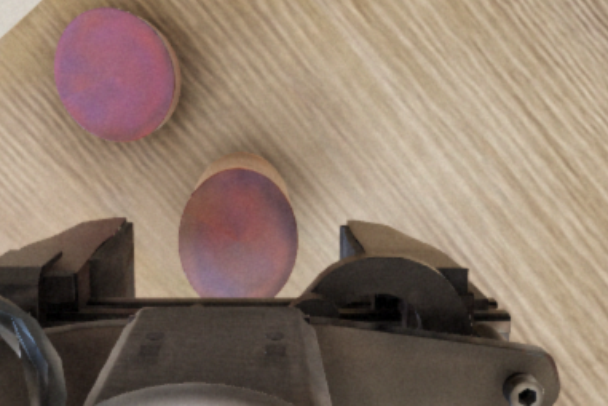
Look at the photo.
> Tell me whether the dark red cylinder seen at (251, 258) or the purple red short cylinder seen at (106, 59) is closer to the end effector's fingertips. Tell me briefly.
It's the dark red cylinder that's closer.
> Looking at the image, does the spot at (284, 3) sit to the right of the end effector?
Yes.
> Calculate the end-effector-frame translation, excluding approach, that aligns the gripper with the spot at (522, 123). (Unit: inches) Tell me briefly.
Go 3.7 inches right and 1.2 inches up.
> Where along the depth axis is the spot at (522, 123), counting from the camera? (Unit: inches) Tell me briefly.
The spot at (522, 123) sits about 8.7 inches away.
> Sideways adjustment for the spot at (503, 230)? (Unit: inches) Tell me briefly.
3.5 inches right.
